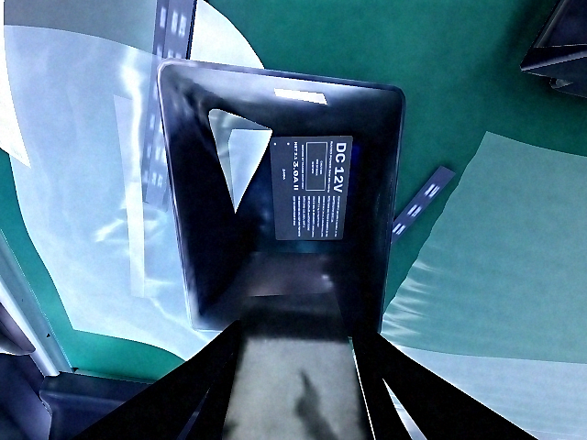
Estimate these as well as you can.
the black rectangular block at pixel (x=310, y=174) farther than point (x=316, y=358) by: 3 cm
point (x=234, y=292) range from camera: 14 cm
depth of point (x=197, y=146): 10 cm
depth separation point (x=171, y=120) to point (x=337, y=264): 8 cm
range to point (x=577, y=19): 9 cm
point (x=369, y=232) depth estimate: 15 cm
